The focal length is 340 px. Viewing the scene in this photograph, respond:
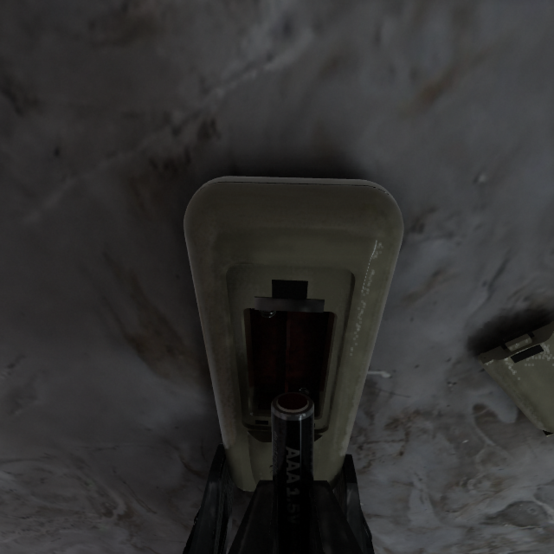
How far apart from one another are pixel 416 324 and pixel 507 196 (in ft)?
0.149

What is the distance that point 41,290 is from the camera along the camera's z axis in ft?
0.357

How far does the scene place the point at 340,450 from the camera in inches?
4.56

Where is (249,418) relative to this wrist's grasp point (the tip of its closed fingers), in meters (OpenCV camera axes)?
(-0.013, -0.014, 0.016)

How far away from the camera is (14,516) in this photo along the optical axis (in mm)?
222

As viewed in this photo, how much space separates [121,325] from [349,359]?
78mm

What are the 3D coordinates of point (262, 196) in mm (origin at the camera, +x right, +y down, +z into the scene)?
(-3, -16, 67)

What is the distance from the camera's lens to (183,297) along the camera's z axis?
10.8 cm

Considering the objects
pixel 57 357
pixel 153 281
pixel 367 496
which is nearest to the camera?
pixel 153 281

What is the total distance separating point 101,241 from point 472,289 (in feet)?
0.360

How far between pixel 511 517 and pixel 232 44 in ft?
0.847

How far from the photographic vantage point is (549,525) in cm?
19.2

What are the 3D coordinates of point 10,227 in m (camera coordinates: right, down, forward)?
(-0.076, -0.014, 0.096)

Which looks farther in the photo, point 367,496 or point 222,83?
point 367,496

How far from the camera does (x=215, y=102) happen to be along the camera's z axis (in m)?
0.075

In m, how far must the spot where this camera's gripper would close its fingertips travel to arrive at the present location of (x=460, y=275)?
0.077

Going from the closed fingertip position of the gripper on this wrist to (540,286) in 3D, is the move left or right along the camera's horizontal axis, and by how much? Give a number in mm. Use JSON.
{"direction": "right", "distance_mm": 73}

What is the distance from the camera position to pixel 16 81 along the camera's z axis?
2.93 inches

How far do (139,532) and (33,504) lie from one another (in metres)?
0.069

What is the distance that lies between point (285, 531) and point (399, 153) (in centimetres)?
9.6

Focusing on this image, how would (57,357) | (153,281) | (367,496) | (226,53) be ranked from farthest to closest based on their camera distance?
(367,496) > (57,357) > (153,281) > (226,53)

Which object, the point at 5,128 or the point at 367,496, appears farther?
the point at 367,496

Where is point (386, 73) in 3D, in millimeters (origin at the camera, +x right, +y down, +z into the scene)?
(23, -42, 70)

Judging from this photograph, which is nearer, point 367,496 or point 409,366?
point 409,366

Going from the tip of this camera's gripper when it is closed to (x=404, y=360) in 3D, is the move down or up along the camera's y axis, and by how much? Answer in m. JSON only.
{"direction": "up", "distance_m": 0.030}

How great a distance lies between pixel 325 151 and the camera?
0.080 metres

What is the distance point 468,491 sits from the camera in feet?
0.567
